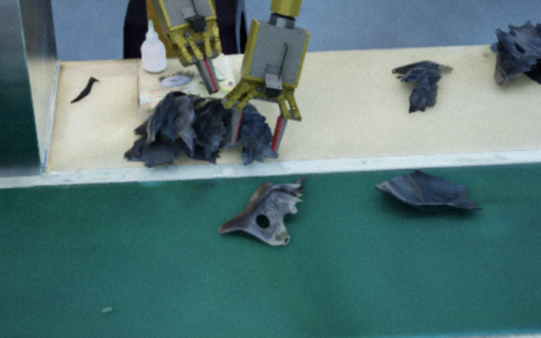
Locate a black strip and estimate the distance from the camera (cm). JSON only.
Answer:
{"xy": [92, 79], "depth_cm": 220.0}

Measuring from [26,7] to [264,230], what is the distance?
0.505 metres

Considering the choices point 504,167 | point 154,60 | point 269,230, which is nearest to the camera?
point 269,230

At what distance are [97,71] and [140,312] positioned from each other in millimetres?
637

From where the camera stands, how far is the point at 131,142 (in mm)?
2062

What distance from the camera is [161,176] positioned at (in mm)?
1989

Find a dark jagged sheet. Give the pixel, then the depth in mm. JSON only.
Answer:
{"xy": [252, 118], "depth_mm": 2030}

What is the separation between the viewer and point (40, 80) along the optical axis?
1.995m

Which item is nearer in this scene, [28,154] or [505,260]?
[505,260]

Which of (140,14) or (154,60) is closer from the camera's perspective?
(154,60)

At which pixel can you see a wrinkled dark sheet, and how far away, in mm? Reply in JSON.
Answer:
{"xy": [203, 132], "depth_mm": 2015}

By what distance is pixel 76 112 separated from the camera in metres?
2.131

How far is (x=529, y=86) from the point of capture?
2.189m

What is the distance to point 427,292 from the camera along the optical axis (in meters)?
1.778

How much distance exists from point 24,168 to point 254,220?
40.0 centimetres

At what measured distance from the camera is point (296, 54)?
1943 mm

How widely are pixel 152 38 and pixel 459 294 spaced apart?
74.8cm

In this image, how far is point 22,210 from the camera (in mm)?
1927

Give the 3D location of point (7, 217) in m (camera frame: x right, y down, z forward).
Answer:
(-0.420, 0.077, 1.915)

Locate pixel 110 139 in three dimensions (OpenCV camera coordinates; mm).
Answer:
(-276, -50, 2067)
